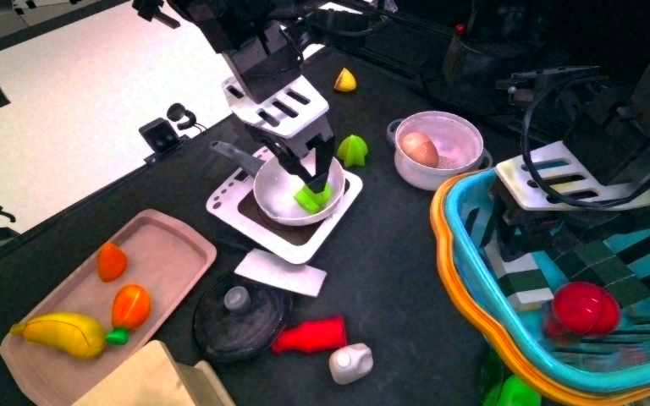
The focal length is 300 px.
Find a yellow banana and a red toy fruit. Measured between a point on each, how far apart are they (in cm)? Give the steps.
Yellow banana: pixel (59, 334), depth ≈ 31.1 cm
Red toy fruit: pixel (568, 303), depth ≈ 29.0 cm
Offset in the image plane ≈ 51.5 cm
Depth offset = 31.1 - 29.0 = 2.1 cm
Straight-line distance = √(offset in the image plane² + depth offset²) = √(51.5² + 2.1²) = 51.5 cm
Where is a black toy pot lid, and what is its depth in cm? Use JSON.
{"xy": [232, 320], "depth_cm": 31.7}
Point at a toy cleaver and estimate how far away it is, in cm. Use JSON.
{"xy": [256, 262], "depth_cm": 36.5}
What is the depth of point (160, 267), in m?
0.385
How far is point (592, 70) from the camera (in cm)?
22.8
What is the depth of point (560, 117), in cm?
49.9
